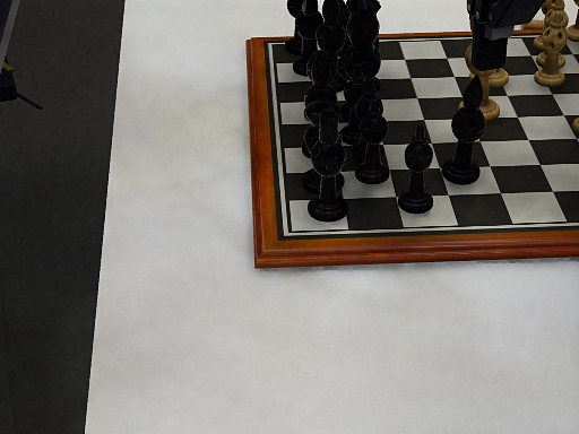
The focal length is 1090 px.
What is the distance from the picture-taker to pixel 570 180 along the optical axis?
840 mm

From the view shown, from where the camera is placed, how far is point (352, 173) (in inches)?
33.50

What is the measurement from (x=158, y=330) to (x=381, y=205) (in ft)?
0.660

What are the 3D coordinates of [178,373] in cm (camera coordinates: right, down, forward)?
(-6.9, 9.7, 67.7)

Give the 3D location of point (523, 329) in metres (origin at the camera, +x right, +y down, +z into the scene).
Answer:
(0.152, 0.073, 0.710)

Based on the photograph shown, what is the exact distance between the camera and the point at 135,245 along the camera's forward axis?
0.794 metres

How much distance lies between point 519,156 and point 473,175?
2.31 inches

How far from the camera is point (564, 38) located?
0.950m

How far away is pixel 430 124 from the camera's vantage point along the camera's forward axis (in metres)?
0.916

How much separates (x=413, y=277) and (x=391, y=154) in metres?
0.148

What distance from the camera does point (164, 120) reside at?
95.3 centimetres

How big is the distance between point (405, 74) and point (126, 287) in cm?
37.3

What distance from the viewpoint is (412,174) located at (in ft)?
2.607

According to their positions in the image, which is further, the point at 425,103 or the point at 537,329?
the point at 425,103

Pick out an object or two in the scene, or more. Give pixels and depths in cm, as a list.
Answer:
- black rook (331,206): 79.3 cm
- small tan pawn (559,40): 94.9 cm

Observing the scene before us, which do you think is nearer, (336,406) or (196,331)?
(336,406)

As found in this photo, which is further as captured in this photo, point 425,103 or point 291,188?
point 425,103

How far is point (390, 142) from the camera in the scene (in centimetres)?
89.1
